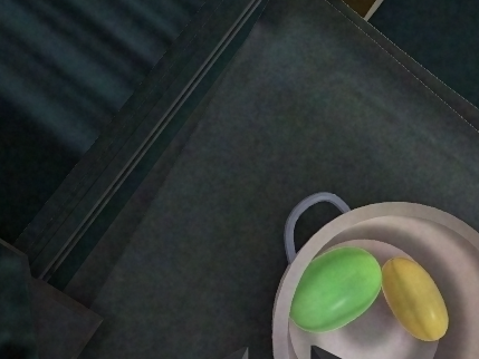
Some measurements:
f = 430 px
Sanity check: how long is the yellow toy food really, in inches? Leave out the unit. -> 1.9
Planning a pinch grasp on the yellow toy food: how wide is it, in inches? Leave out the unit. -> 1.1
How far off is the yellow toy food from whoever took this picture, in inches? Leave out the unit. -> 8.7
